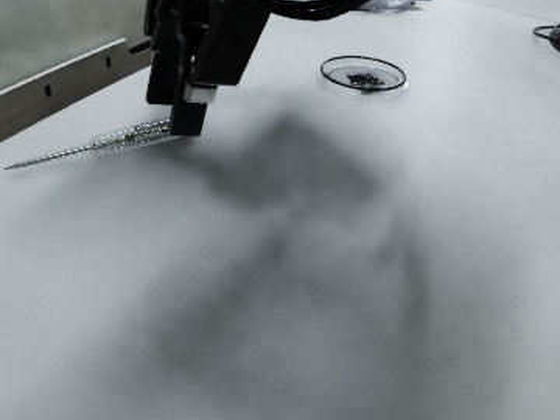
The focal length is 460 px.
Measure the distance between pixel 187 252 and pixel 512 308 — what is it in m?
0.167

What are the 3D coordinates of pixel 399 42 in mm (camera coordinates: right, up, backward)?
(144, 195, -512)

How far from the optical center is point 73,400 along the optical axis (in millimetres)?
164

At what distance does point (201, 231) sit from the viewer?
24.9 centimetres

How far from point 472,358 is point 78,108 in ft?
1.094

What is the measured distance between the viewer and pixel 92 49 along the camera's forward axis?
0.517 meters

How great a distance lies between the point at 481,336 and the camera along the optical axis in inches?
7.80

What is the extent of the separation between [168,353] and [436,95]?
327 millimetres

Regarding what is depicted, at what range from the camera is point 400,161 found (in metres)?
0.311

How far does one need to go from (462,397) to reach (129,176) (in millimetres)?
225

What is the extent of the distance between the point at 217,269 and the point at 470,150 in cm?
21.2

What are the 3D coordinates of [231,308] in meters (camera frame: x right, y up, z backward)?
(-0.022, -0.046, -0.209)

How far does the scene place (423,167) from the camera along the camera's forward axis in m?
0.306

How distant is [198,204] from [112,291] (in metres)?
0.077

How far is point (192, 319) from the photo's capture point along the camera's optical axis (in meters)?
0.203

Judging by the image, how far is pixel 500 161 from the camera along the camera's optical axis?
12.41 inches

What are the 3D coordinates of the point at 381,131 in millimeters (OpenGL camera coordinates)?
(78, 58, -342)

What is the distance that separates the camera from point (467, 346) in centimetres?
19.4
